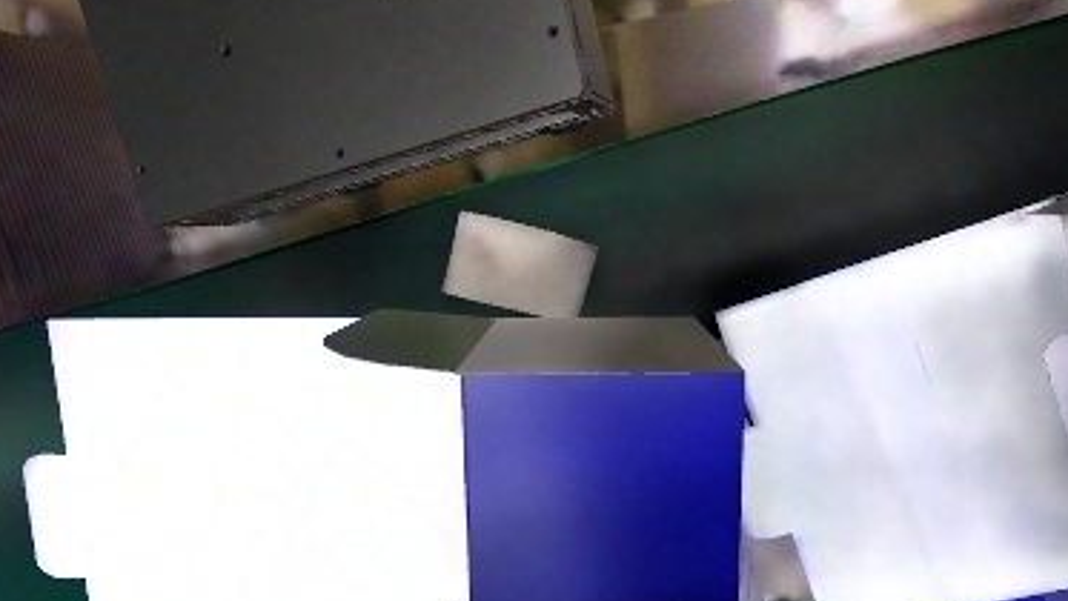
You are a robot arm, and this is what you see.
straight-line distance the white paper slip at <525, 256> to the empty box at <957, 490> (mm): 202
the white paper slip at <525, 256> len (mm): 67
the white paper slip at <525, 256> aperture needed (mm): 40
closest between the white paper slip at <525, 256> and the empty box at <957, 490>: empty box
